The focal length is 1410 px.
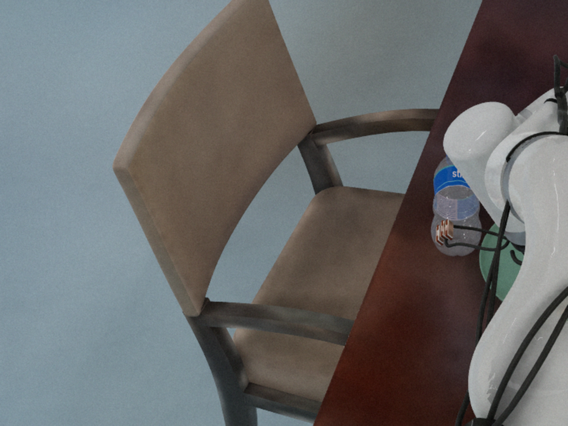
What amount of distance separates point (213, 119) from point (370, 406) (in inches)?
27.44

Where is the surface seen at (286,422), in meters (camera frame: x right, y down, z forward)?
(0.005, 0.419, 2.822)

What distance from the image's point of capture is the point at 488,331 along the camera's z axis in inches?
45.10

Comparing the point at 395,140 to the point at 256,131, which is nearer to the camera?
the point at 256,131

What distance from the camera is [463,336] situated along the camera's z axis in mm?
1899

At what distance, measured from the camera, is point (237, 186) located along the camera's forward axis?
2.40 metres

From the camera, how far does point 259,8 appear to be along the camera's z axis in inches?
95.19

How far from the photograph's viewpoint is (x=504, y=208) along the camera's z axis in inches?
50.46

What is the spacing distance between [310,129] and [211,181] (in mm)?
301

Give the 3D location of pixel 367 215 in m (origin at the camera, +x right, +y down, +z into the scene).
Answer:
(0.148, 0.005, 2.513)

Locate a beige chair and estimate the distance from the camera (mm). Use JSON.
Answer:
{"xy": [218, 116], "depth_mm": 2357}

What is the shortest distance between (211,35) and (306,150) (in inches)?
13.81

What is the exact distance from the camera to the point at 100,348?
120.03 inches

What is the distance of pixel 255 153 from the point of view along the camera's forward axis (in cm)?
244.9

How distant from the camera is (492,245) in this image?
200.5 cm

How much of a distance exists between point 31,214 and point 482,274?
1727 mm

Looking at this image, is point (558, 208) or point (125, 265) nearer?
point (558, 208)

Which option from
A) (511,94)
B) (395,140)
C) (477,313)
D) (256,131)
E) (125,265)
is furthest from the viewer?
(395,140)
